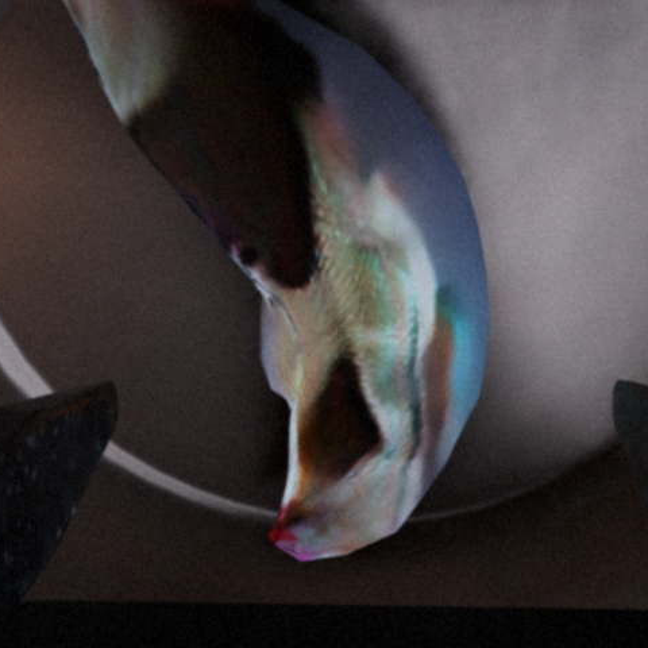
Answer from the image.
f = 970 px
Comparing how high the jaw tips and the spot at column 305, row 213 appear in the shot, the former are lower.
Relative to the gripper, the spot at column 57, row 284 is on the left.
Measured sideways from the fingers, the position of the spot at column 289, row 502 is 20 millimetres to the left.
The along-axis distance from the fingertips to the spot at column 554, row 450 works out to 75 millimetres.
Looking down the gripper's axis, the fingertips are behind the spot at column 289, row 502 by 51 millimetres.
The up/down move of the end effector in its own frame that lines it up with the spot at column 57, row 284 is 6 millimetres up.
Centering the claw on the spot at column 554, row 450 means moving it 46 millimetres to the right and 41 millimetres down.
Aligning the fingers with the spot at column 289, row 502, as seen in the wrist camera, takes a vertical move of 45 millimetres down.
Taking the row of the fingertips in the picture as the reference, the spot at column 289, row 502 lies below it.
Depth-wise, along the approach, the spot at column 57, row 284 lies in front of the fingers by 57 millimetres.
